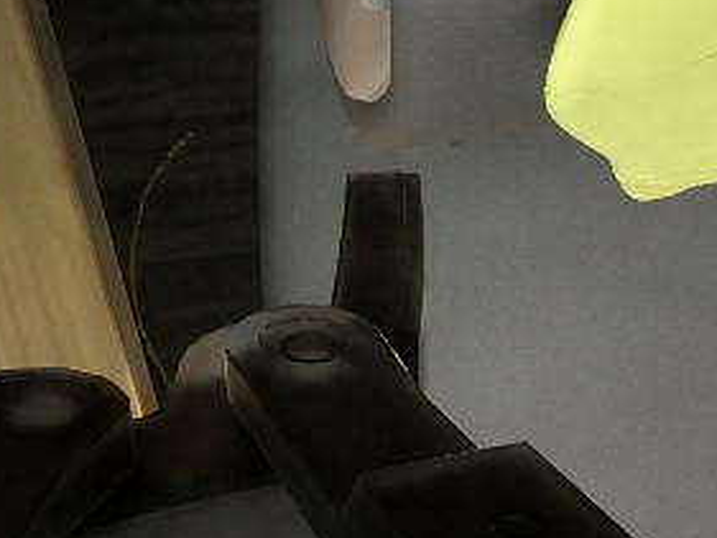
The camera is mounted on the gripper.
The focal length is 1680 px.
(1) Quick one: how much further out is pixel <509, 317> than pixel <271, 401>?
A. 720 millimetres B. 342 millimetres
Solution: A.
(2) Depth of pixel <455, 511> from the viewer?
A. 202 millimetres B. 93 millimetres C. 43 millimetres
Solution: B.
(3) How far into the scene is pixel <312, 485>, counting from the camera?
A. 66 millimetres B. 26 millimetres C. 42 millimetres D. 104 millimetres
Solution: D.
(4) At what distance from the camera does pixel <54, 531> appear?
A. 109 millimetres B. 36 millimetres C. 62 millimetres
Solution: A.
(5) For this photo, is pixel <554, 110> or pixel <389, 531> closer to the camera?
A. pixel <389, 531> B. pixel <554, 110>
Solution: A.
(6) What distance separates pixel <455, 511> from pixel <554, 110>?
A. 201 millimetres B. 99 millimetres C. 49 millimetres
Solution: A.
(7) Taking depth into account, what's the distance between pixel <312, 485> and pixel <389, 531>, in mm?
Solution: 12 millimetres
